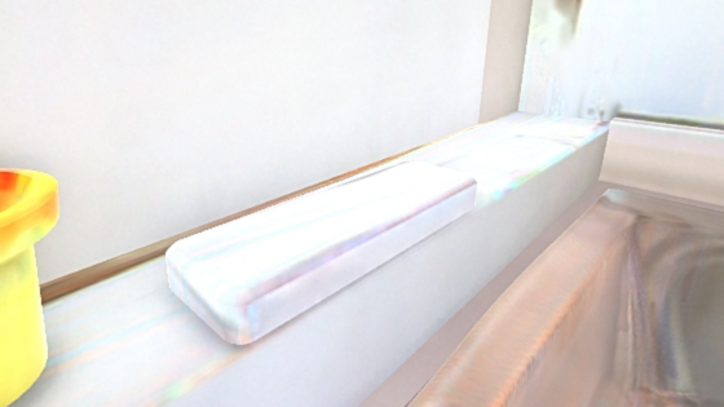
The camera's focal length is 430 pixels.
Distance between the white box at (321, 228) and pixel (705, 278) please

about 36.2 cm

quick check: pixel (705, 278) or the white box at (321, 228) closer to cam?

the white box at (321, 228)

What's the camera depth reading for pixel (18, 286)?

about 10.9 cm

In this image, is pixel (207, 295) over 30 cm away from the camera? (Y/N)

N

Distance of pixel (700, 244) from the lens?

about 38.8 cm

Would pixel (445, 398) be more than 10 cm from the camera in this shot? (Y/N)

Y

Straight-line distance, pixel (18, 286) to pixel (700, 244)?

about 45.6 cm

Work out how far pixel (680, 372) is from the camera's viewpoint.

about 42.3 cm

